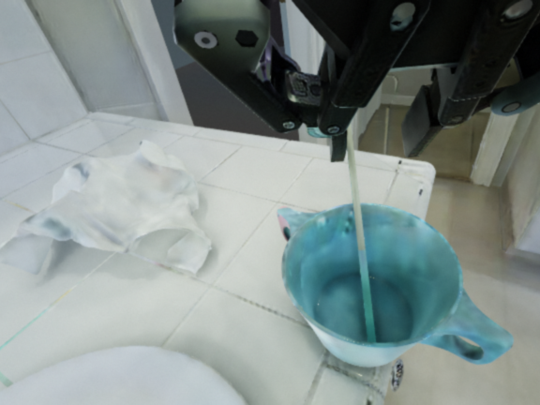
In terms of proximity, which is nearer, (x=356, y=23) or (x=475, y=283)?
(x=356, y=23)

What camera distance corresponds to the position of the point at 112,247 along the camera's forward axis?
243 mm

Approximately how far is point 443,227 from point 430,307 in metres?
1.495

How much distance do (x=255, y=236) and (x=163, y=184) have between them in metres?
0.139

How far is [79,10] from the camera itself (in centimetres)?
56.1

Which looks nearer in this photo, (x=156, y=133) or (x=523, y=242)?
(x=156, y=133)

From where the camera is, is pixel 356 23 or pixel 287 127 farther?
pixel 287 127

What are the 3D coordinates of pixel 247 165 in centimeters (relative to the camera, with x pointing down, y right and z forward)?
(-4.8, -2.7, 37.7)

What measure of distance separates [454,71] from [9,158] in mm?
610

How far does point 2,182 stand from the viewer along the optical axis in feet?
1.427

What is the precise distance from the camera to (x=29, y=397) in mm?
178

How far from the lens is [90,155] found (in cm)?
46.6

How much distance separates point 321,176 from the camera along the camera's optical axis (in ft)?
1.095

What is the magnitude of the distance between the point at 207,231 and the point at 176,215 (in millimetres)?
38

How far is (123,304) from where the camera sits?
243 mm

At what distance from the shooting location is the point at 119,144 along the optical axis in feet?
1.572

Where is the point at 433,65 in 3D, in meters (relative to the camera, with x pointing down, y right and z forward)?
(-0.044, 0.052, 0.086)
